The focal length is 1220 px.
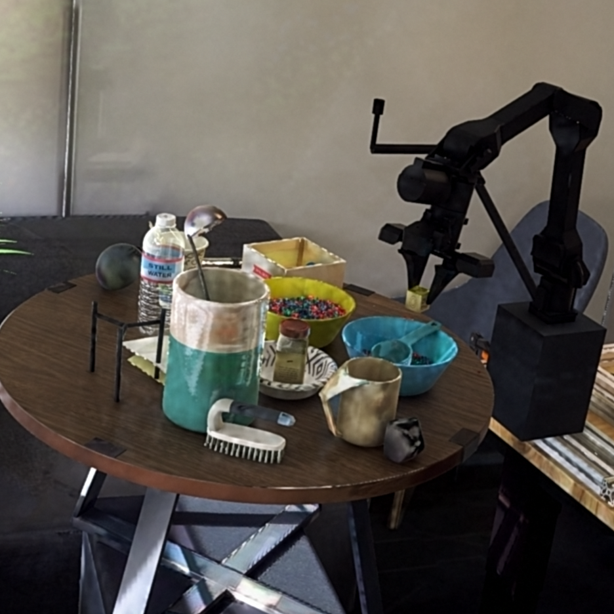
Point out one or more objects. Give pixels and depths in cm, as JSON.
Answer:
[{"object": "yellow bowl", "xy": [292, 289], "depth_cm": 202.5}, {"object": "black stand", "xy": [117, 389], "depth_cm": 168.8}, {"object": "wooden toy block", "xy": [414, 303], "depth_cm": 192.0}]

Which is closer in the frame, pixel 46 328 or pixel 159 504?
pixel 159 504

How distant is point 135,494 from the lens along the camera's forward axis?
2685 mm

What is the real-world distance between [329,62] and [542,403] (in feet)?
4.703

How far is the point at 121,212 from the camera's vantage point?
10.685 feet

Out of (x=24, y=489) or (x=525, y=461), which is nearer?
(x=525, y=461)

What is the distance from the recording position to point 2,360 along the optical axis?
1.773 meters

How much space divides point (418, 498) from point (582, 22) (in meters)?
1.448

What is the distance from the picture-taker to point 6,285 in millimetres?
2993

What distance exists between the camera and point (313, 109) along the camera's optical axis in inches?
130.75

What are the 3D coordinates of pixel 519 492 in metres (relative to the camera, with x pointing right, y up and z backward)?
(0.407, -0.354, -2.325)

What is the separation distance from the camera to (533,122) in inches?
75.62

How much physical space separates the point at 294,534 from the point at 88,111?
1399mm

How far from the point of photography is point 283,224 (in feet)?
11.267

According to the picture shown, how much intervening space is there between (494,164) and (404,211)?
0.306m

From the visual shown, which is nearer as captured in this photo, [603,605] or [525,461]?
[525,461]

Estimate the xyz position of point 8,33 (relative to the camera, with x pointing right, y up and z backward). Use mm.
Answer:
(-730, 669, -2973)

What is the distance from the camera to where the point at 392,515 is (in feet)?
10.938
